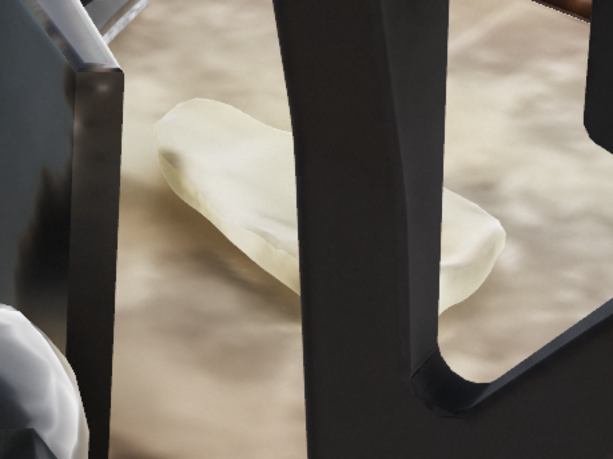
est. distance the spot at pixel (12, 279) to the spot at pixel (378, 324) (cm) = 14.1
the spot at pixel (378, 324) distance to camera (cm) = 32.6
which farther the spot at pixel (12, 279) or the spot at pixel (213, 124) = spot at pixel (213, 124)
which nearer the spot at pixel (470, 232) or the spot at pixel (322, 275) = spot at pixel (322, 275)
